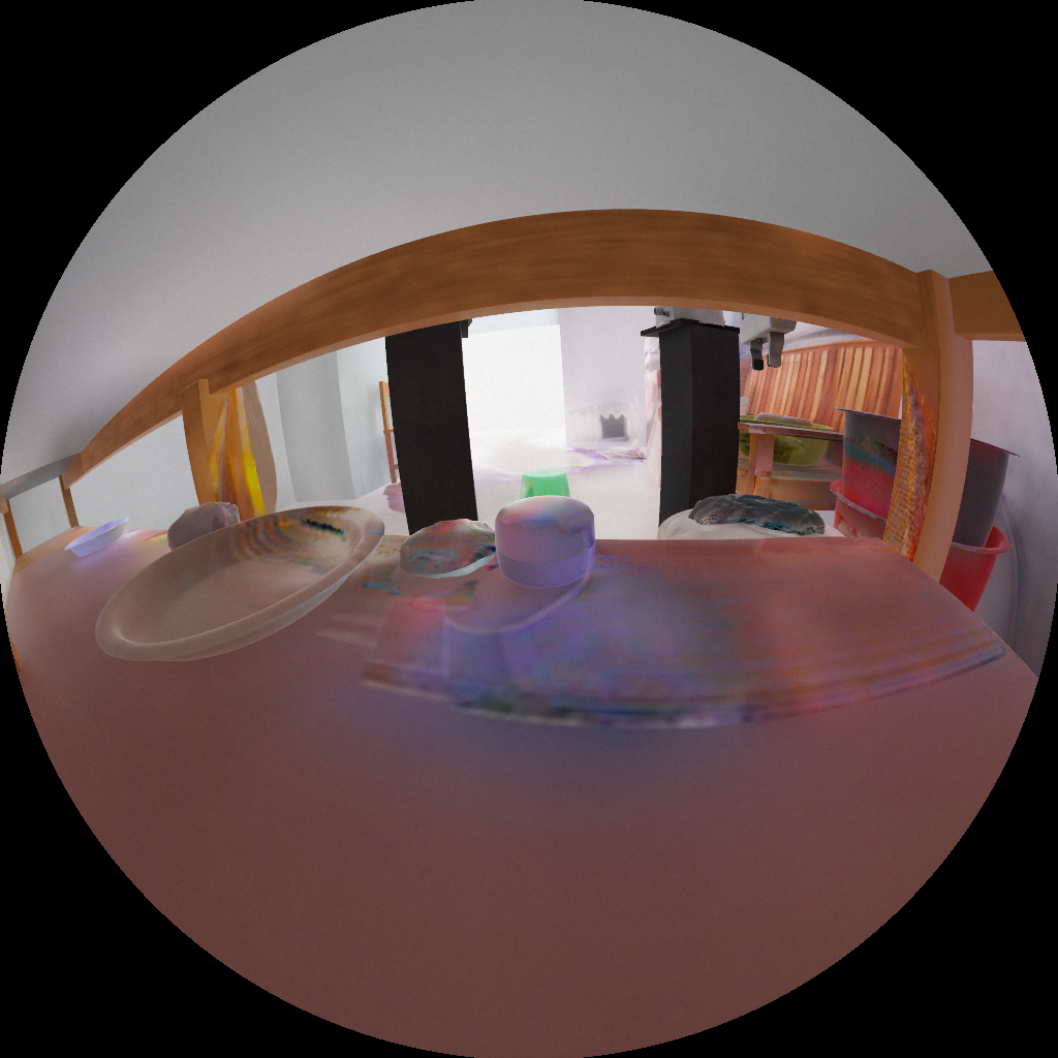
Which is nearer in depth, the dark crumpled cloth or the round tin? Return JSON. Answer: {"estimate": "round tin"}
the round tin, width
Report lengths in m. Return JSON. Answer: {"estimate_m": 0.060}
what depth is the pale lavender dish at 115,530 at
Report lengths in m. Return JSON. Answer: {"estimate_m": 0.395}
